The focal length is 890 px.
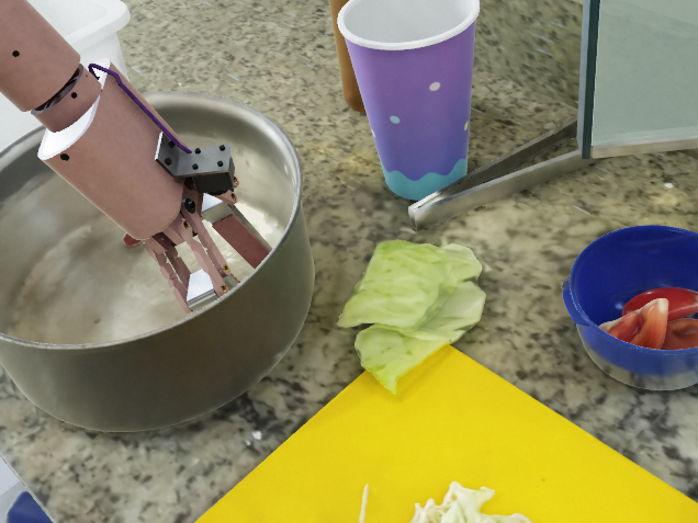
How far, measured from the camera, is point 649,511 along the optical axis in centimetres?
51.8

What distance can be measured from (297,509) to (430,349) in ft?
0.460

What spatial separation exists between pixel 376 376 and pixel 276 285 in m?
0.090

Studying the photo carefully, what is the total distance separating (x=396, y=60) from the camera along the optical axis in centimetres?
63.7

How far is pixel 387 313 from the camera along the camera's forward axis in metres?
0.623

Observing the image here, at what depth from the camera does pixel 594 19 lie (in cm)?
35.1

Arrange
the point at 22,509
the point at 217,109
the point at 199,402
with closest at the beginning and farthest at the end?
the point at 199,402 → the point at 217,109 → the point at 22,509

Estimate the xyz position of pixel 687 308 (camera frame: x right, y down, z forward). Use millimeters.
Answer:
(225, 31, 593)

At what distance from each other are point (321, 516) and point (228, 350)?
120 millimetres

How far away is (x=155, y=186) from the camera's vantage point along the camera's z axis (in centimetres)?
54.3

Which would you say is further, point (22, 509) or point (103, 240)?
point (22, 509)

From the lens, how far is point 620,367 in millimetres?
564

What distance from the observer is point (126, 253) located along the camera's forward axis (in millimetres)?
744

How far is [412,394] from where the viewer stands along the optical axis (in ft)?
1.968

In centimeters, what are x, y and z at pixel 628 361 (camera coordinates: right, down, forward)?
(17.3, 6.2, 55.3)

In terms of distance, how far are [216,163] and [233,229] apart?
0.307 ft

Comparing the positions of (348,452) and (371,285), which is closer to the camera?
(348,452)
